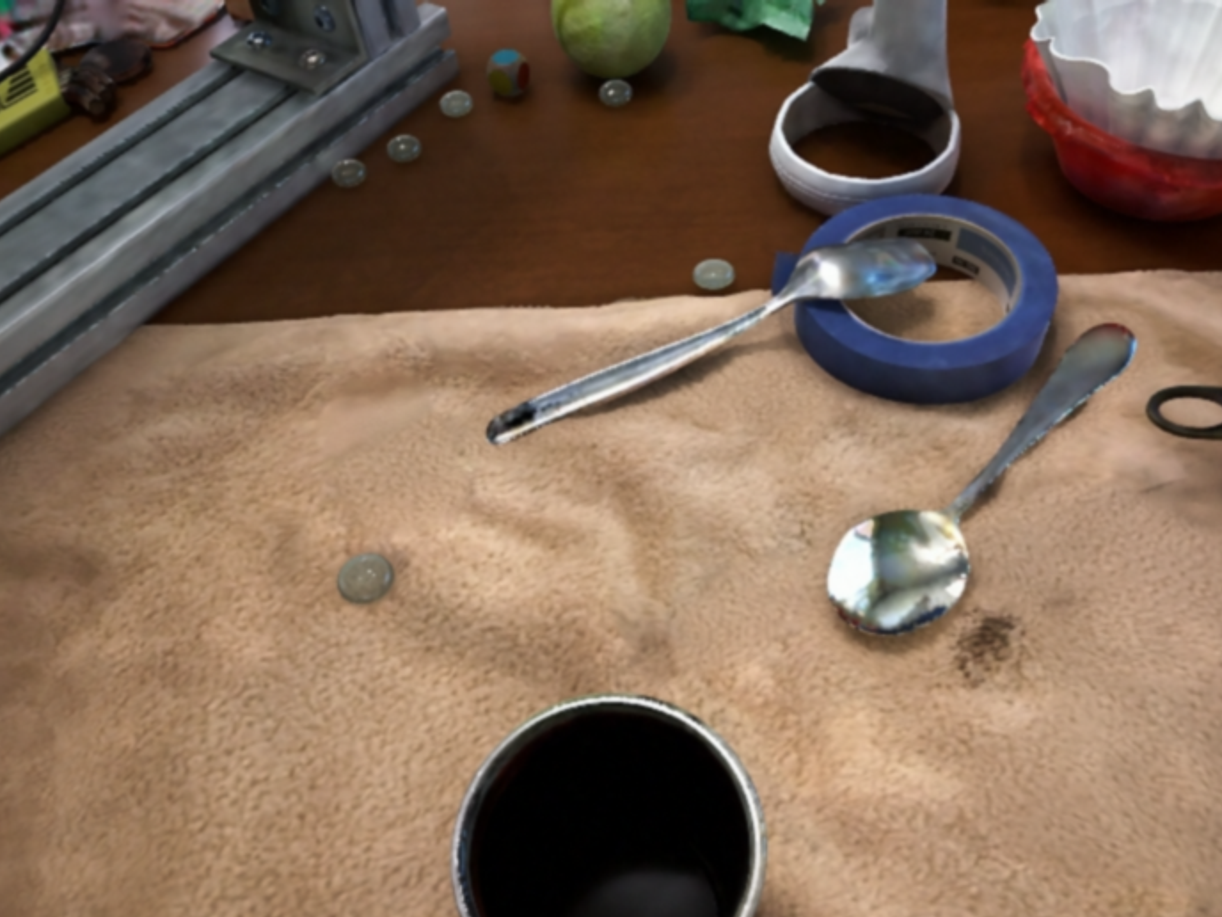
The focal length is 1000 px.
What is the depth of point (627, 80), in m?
0.57
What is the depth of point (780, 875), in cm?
30.2
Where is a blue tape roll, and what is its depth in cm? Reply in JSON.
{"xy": [1031, 306], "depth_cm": 41.0}
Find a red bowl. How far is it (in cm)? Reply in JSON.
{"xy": [1192, 198], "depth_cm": 44.9}
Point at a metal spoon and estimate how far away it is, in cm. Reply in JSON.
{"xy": [906, 566], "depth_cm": 37.0}
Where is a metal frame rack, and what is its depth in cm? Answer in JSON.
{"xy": [171, 207], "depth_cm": 46.0}
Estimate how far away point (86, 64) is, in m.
0.60
